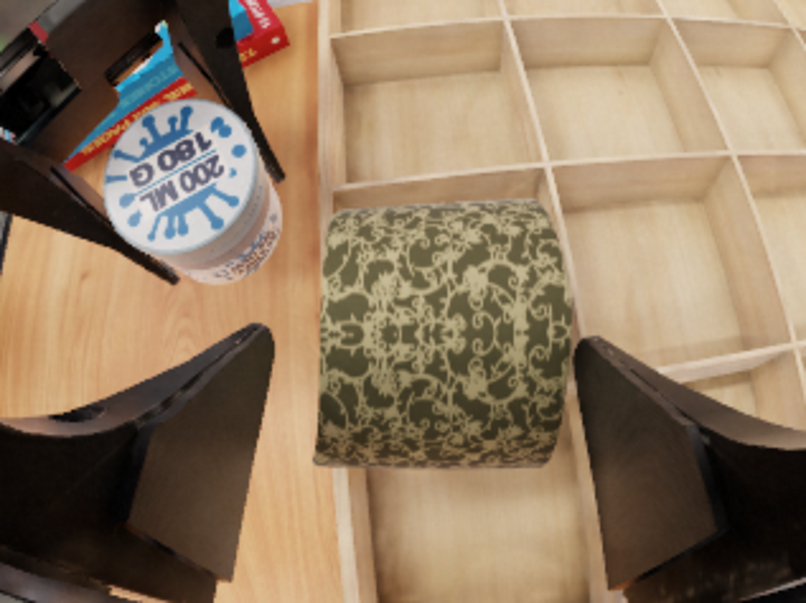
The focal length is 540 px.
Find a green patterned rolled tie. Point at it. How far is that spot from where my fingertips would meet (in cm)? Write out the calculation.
Where the fingertips would meet: pixel (420, 326), depth: about 14.4 cm
Green patterned rolled tie: pixel (400, 337), depth: about 14.3 cm
Ahead = object depth - fingertip depth = 14.3 - 14.4 = -0.1 cm
Right of the fingertips: about -0.5 cm
Down from the fingertips: about 0.3 cm
Total distance = sqrt(ahead^2 + right^2 + down^2) = sqrt((-0.1)^2 + (-0.5)^2 + 0.3^2) = 0.6 cm
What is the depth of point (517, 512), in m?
0.246
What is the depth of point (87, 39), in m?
0.140
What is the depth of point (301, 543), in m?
0.252
